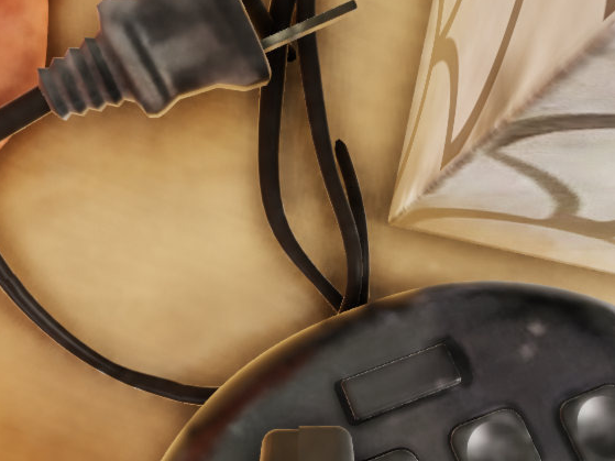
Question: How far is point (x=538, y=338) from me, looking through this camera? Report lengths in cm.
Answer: 12.1 cm

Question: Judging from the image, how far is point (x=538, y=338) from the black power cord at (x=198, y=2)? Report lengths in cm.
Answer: 7.0 cm

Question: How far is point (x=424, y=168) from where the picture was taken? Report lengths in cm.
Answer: 13.4 cm

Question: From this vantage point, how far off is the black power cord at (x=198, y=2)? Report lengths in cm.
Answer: 13.0 cm

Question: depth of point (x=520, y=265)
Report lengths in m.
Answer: 0.160 m

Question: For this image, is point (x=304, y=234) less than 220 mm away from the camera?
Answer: yes

